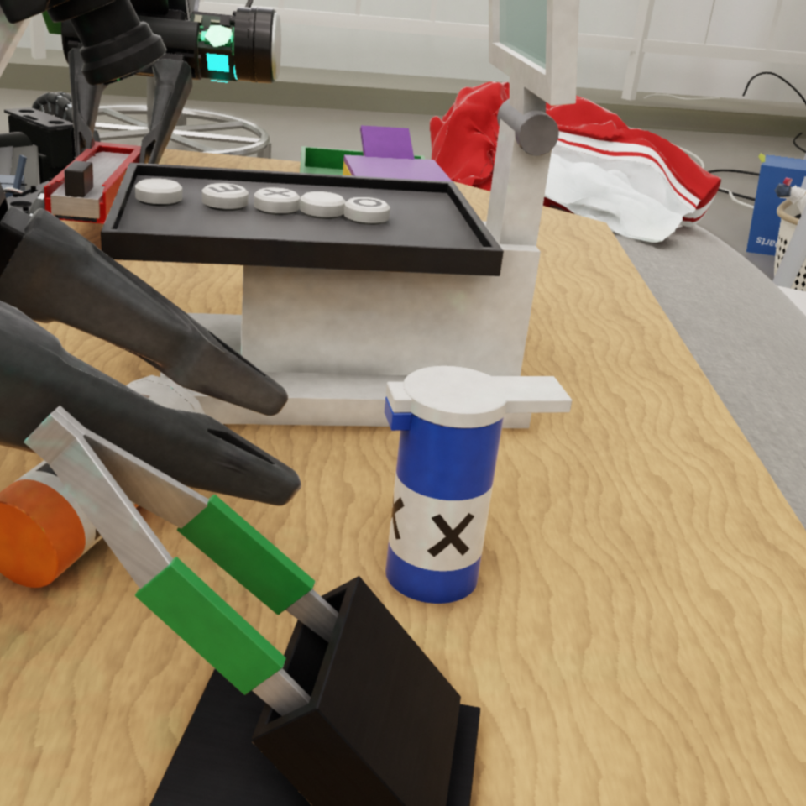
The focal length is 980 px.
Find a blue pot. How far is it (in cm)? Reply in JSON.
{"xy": [447, 562], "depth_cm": 25.8}
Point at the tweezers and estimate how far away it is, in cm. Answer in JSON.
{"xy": [110, 495], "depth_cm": 17.7}
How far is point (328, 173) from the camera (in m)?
0.658
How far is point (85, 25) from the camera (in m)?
0.193
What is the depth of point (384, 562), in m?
0.279
